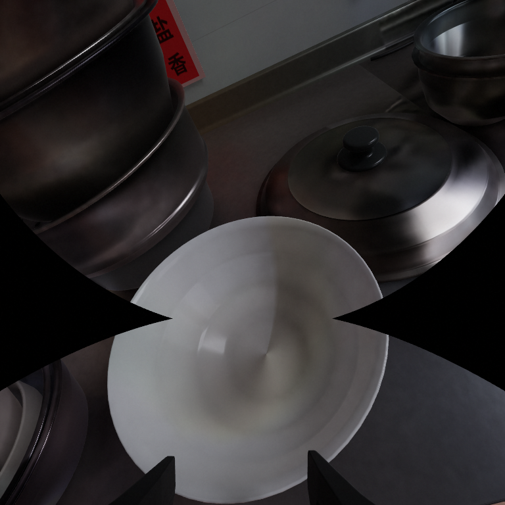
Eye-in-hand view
In the gripper's forward direction, the gap from the tips to the spot at pixel (118, 104) measures 13 centimeters.
The spot at pixel (112, 447) lies to the gripper's left.
Measured from the camera, the spot at pixel (417, 265) is 27 centimeters away.
